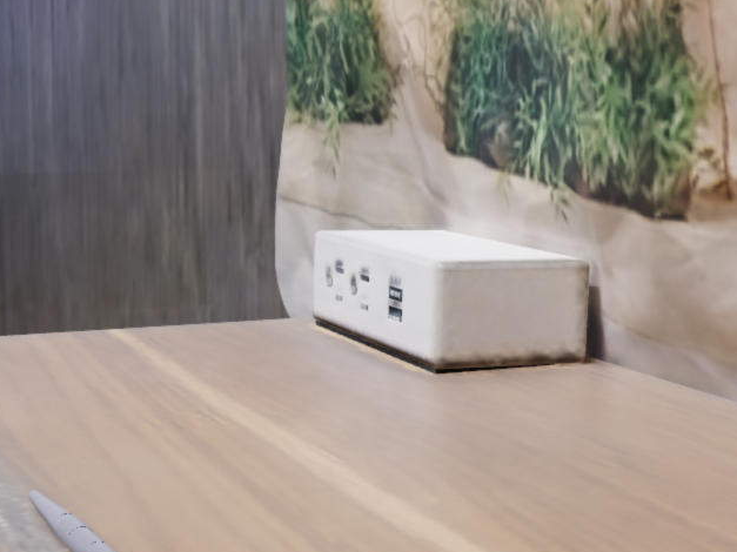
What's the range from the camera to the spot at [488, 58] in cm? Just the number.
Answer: 69.3
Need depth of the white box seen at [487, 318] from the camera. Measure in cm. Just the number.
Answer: 59.7
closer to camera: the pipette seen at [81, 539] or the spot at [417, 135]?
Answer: pipette seen at [81, 539]
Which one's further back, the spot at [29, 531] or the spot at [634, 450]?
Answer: spot at [634, 450]
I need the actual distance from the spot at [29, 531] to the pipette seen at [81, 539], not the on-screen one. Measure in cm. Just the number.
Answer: 3.4
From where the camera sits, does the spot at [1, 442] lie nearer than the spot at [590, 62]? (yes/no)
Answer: Yes
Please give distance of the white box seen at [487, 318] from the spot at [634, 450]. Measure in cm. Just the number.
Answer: 13.7
